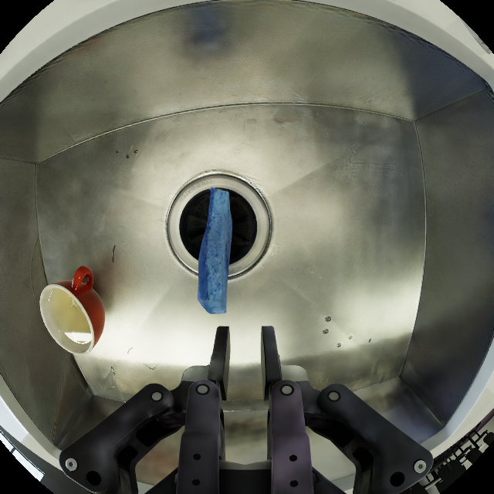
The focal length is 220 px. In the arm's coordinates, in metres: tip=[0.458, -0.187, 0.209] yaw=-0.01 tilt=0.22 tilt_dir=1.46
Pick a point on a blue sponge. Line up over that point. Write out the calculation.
Blue sponge: at (210, 253)
Going straight down, the gripper lands at: (243, 275)
Error right in the image ≈ -0.026 m
Error up in the image ≈ 0.039 m
Image right, in the arm's axes = (cos(yaw), sin(yaw)) = (cos(-0.01), sin(-0.01)) = (1.000, -0.010)
Image up, in the arm's axes = (-sin(yaw), cos(yaw)) = (0.010, 1.000)
Move = error right × image right + error up × image up = -0.026 × (1.000, -0.010) + 0.039 × (0.010, 1.000) = (-0.026, 0.039) m
Target = tip + move = (0.458, -0.187) + (-0.026, 0.039) = (0.432, -0.148) m
Length of the move = √((-0.026)² + 0.039²) = 0.047 m
Lined up to begin with (within 0.02 m)? 0.047 ≥ 0.02, so no
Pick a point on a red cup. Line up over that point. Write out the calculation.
Red cup: at (62, 301)
Going straight down, the gripper lands at: (243, 275)
Error right in the image ≈ -0.218 m
Error up in the image ≈ -0.022 m
Image right, in the arm's axes = (cos(yaw), sin(yaw)) = (cos(-0.01), sin(-0.01)) = (1.000, -0.010)
Image up, in the arm's axes = (-sin(yaw), cos(yaw)) = (0.010, 1.000)
Move = error right × image right + error up × image up = -0.218 × (1.000, -0.010) + (-0.022) × (0.010, 1.000) = (-0.218, -0.020) m
Target = tip + move = (0.458, -0.187) + (-0.218, -0.020) = (0.240, -0.207) m
Length of the move = √((-0.218)² + (-0.020)²) = 0.219 m
Lined up to begin with (within 0.02 m)? 0.219 ≥ 0.02, so no
